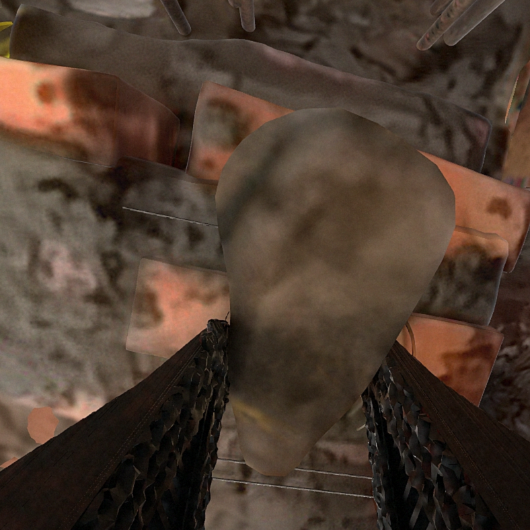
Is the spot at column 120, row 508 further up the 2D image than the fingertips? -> no
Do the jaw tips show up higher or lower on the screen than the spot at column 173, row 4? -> lower
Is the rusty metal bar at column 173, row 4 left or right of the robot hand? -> left
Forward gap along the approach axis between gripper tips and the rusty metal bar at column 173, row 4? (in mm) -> 183
